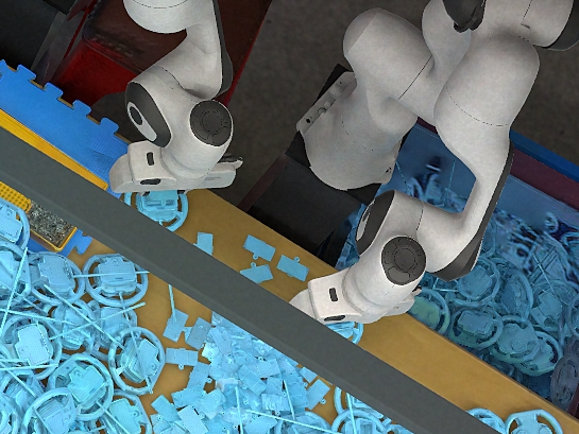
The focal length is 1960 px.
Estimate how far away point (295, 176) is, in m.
3.373
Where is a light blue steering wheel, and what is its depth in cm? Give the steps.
Position in the image: (128, 284)
Edge pixels: (85, 263), (141, 298)
Size in the image = √((141 − 85)² + (298 − 263)²) = 66 px
True size ≈ 10.9 cm
Depth = focal length × true size ÷ size in the image = 1960 × 10.9 ÷ 66 = 323.7 cm
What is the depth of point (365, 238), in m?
2.901
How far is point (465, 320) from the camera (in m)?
3.854
